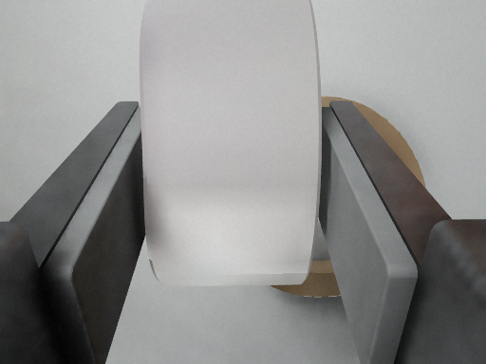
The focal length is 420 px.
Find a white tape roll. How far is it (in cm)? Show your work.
Position in the image: (233, 216)
Edges: (142, 143), (321, 143)
Apparent size = 321 - 142 = 179 px
Real size ~ 2.8 cm
Depth = focal length * real size / apparent size = 420 * 2.8 / 179 = 6.6 cm
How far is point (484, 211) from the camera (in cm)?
22.0
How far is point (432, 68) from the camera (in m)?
0.216
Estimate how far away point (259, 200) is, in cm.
6.7
